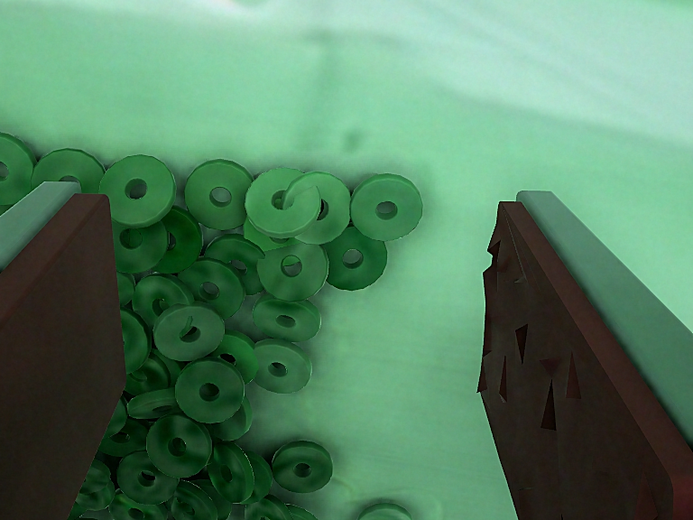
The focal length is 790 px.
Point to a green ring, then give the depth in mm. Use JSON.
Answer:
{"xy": [226, 216], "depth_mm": 109}

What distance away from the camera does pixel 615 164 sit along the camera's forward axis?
0.359 feet

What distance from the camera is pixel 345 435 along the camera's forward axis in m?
0.130

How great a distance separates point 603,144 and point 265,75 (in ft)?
0.153

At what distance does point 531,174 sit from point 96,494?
8.6 cm

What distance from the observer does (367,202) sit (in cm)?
10.7

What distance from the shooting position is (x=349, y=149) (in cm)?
10.8

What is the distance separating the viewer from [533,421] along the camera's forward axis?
0.199 ft

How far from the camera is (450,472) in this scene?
0.439 feet

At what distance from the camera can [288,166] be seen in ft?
0.359

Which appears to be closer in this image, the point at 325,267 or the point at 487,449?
the point at 325,267

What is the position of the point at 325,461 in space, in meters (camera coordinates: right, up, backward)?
(-0.003, -0.033, -0.129)

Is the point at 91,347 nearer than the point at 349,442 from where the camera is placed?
Yes

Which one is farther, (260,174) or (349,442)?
(349,442)

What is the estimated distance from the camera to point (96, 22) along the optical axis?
0.330 ft

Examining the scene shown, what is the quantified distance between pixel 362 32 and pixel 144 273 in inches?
1.85

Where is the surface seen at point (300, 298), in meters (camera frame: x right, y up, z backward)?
(-0.006, -0.005, -0.109)

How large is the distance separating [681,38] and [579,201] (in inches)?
0.98
